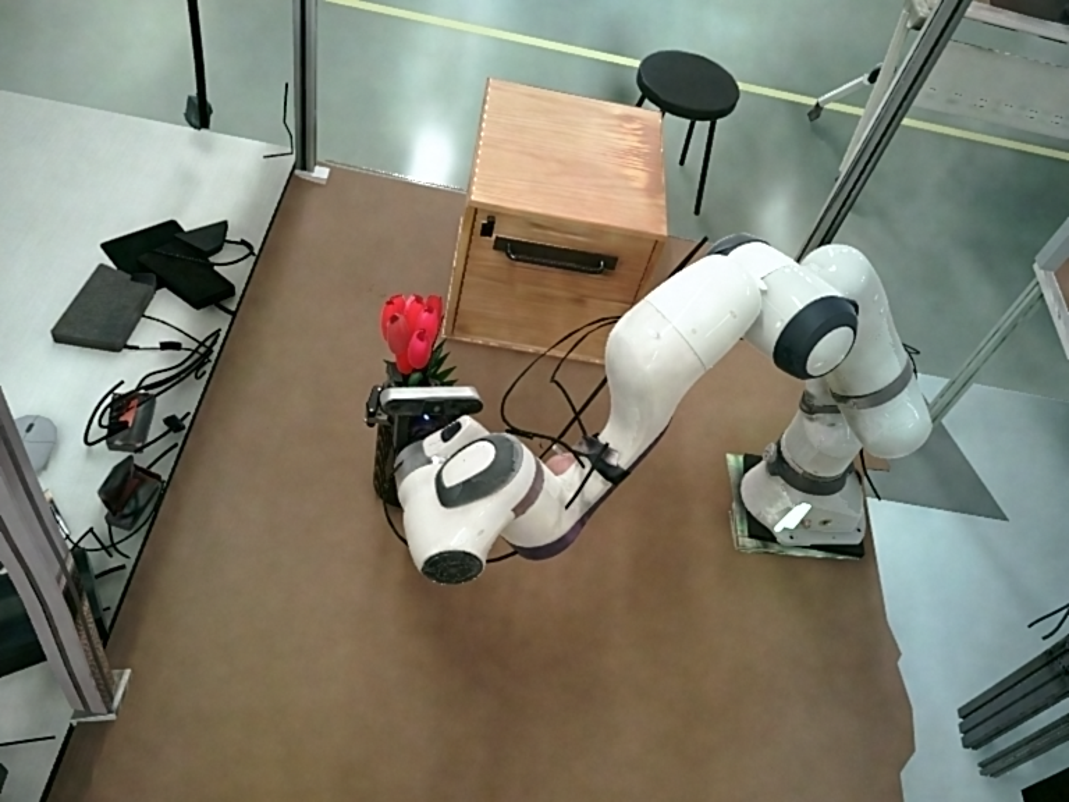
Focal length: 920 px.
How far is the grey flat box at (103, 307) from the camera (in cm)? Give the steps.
Actual size: about 11.7 cm
Opposite edges: (79, 292), (136, 328)
Size in the image = sqrt((136 - 79)^2 + (328 - 292)^2) = 67 px
Distance = focal length * actual size / size in the image = 920 * 11.7 / 67 = 160.7 cm
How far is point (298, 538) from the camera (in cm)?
141.2
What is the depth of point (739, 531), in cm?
157.0
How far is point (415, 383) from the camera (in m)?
1.28
